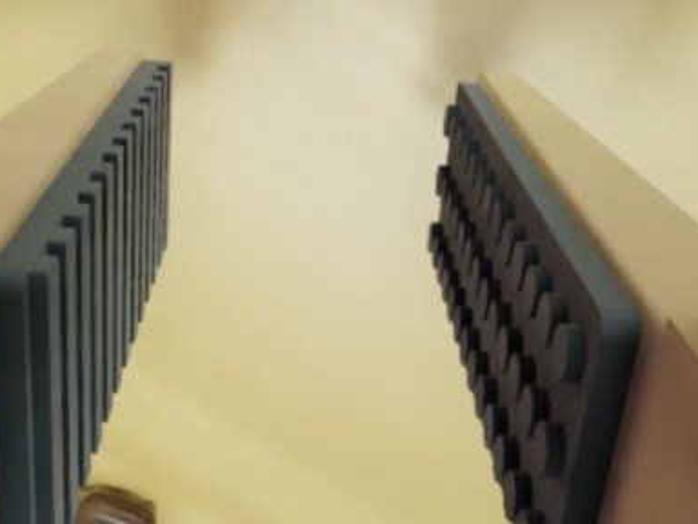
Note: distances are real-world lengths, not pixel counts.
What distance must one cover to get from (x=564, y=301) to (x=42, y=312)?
0.029 metres

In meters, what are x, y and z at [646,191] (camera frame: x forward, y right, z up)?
(0.070, 0.020, 0.005)

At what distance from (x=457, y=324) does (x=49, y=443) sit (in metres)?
0.041

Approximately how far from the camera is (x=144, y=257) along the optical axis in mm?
88

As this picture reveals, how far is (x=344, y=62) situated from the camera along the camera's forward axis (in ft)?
0.456

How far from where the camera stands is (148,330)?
156mm

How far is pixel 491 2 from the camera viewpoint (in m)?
0.136

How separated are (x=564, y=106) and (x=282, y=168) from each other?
0.039 metres

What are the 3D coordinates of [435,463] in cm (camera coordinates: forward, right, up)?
(16.3, 1.4, -3.2)

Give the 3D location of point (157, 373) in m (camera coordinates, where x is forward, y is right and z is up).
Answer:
(0.159, -0.030, -0.017)

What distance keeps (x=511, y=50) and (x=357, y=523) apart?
79mm

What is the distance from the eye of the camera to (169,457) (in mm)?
165

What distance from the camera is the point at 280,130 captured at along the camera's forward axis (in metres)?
0.143

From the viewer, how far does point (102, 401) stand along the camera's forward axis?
7.2 cm

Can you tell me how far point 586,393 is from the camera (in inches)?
2.13

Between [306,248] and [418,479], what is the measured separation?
0.043 metres

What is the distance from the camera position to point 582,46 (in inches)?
5.41
